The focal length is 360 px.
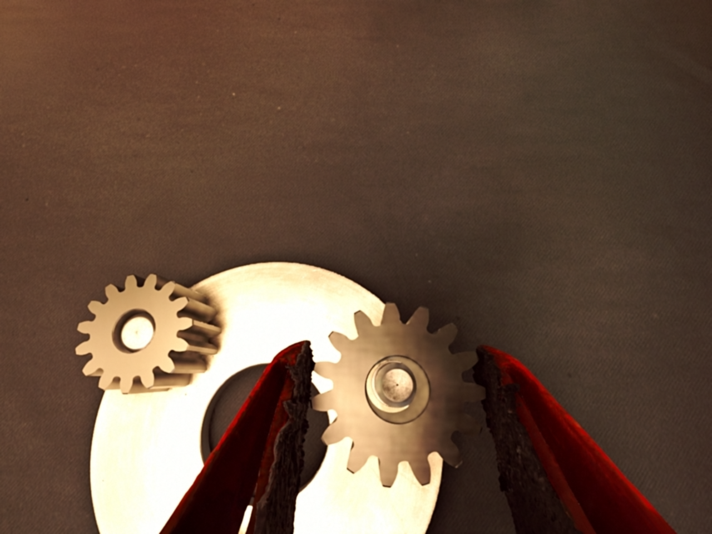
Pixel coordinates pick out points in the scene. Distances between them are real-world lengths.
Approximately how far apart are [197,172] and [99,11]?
0.445 ft

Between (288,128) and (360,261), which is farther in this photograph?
(288,128)

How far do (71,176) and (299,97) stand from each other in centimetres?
12.6

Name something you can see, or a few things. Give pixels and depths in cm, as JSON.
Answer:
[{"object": "metal gear", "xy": [176, 362], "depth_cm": 12.7}]

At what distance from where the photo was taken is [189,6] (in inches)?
8.62

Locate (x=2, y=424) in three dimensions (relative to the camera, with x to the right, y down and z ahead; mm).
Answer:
(-150, 67, 155)

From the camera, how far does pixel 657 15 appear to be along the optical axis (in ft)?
0.65

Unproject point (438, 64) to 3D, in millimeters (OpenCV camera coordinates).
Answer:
(44, -110, 197)

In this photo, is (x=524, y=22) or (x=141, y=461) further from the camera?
(x=524, y=22)

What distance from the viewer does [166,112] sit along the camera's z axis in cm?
19.7

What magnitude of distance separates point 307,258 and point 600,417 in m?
0.14

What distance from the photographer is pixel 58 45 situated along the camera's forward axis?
8.48 inches

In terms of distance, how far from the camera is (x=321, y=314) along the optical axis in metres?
0.15

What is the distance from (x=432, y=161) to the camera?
180 millimetres

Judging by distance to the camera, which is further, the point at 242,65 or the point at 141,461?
the point at 242,65

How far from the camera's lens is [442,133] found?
0.605 ft

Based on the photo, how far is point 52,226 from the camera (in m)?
0.18

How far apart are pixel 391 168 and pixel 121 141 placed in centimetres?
14.4
